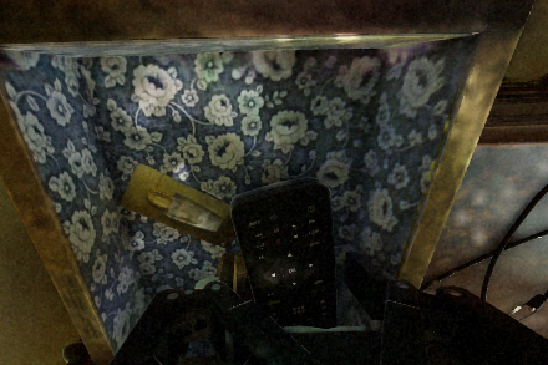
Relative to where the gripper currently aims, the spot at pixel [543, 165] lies 209 millimeters to the right and 58 millimeters up.
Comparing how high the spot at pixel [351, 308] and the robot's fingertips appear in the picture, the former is lower.
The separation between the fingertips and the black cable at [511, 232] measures 220 millimeters.
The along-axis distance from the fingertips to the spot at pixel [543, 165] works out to 49 millimeters.
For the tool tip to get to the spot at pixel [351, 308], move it 48 millimeters to the right, 39 millimeters down and 5 millimeters forward.
